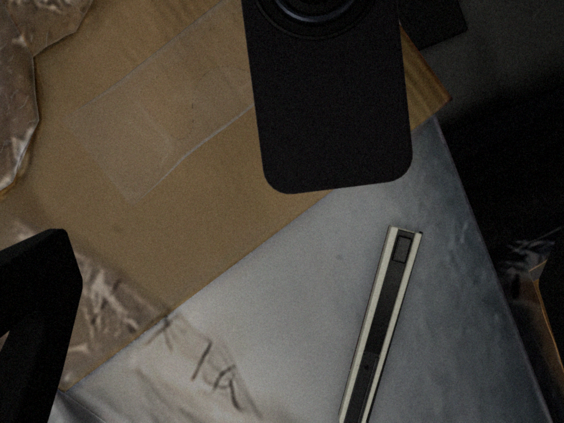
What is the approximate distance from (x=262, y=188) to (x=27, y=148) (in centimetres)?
14.4

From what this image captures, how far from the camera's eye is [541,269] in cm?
42.0

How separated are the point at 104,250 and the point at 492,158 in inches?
27.31

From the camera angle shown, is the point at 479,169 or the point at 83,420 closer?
the point at 83,420

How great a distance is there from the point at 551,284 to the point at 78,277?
88mm

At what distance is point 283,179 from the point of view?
0.143 m

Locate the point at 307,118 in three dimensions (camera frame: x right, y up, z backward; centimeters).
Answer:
(0.7, 2.7, -14.1)

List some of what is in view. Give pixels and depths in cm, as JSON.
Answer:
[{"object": "trimming knife", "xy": [386, 292], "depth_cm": 29.1}, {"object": "clear plastic bag", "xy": [144, 123], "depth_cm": 26.3}]

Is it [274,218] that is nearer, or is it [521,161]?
[274,218]

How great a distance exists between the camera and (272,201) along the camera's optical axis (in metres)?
0.291

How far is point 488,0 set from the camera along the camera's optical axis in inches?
30.15

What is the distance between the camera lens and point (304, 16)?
0.139 m

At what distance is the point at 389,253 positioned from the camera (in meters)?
0.287

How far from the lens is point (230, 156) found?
0.949 ft

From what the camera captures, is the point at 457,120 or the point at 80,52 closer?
the point at 80,52

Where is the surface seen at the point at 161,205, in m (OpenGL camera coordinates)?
(-0.073, 0.004, -0.292)

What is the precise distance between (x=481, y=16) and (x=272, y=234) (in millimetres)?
660

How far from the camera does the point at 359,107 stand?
0.140 metres
